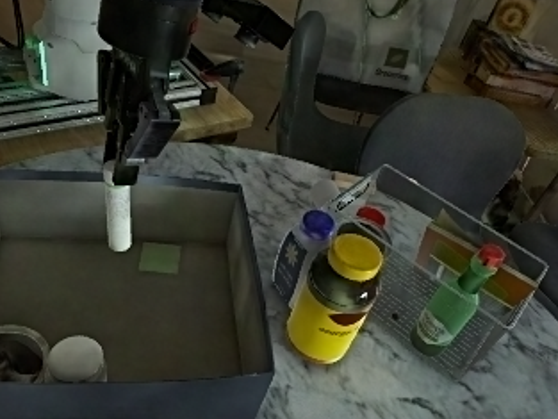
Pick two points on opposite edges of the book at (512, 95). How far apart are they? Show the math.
Actual span ≈ 35.8 cm
Edge pixels: (463, 81), (548, 106)
Span in the image = sqrt((548 - 463)^2 + (106 - 81)^2) = 89 px
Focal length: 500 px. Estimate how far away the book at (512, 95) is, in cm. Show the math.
Distance from the camera = focal length * actual span / span in the image = 500 * 35.8 / 89 = 201.1 cm
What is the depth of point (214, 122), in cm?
101.0
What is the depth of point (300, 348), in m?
0.598
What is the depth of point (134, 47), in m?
0.376
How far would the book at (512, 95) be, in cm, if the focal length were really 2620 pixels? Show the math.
Distance from the camera = focal length * actual span / span in the image = 2620 * 35.8 / 89 = 1053.9 cm
